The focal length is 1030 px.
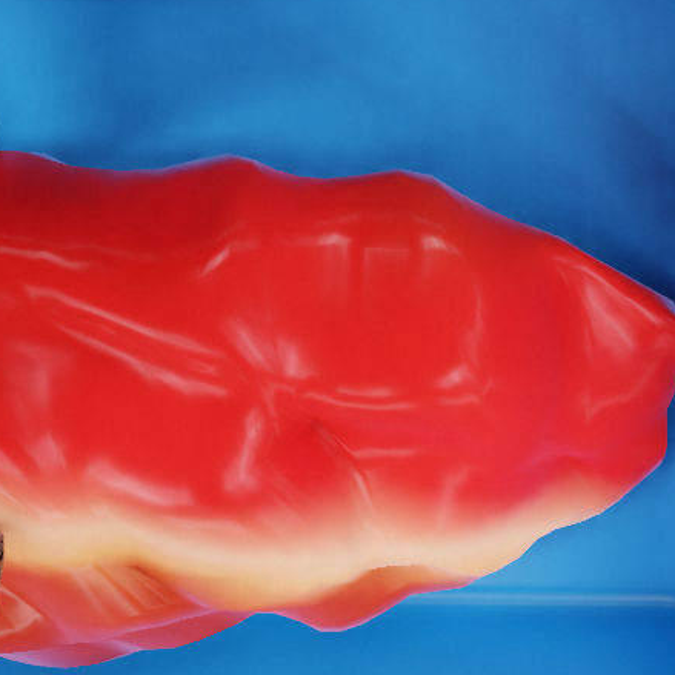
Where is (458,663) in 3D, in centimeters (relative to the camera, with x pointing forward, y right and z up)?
(25.7, 3.1, -8.2)

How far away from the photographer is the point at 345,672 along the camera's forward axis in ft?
0.85

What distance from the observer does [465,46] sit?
19.6 cm

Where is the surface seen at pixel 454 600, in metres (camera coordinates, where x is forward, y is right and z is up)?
(0.271, 0.031, -0.070)

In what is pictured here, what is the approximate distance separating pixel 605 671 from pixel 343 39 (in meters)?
0.16

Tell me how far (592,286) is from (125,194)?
8.7 cm

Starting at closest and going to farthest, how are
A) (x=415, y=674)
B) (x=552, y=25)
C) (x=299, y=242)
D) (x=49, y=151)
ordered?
(x=299, y=242), (x=552, y=25), (x=49, y=151), (x=415, y=674)

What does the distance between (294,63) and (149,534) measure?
0.09 metres

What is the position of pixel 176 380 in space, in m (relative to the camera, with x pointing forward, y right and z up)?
(0.173, -0.027, -0.007)

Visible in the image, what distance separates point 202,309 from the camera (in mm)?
162

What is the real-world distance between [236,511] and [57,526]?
0.105ft

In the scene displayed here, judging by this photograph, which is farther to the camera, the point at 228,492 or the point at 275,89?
the point at 275,89

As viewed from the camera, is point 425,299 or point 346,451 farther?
point 346,451

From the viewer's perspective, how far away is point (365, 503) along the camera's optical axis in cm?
20.3

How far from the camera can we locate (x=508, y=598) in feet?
0.88

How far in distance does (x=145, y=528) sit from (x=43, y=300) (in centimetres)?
5.0

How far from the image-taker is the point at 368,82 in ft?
0.66

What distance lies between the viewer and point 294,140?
0.21m

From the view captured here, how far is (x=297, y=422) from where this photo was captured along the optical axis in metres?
0.18

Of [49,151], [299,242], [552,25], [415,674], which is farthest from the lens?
[415,674]

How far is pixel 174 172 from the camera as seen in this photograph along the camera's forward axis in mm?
171

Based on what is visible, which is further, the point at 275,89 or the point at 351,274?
the point at 275,89

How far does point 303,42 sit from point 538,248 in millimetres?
61
